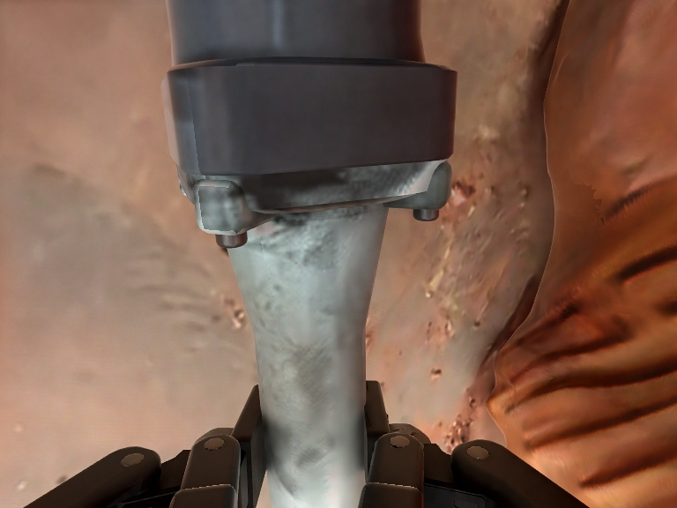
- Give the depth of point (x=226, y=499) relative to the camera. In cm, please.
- approx. 8.4 centimeters
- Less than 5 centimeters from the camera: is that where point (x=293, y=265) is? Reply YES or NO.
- NO
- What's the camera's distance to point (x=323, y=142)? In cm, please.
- approx. 8.3 centimeters
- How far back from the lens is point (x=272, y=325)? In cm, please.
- approx. 11.1 centimeters
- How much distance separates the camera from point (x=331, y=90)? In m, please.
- approx. 0.081 meters
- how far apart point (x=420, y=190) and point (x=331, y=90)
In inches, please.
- approx. 1.2 inches
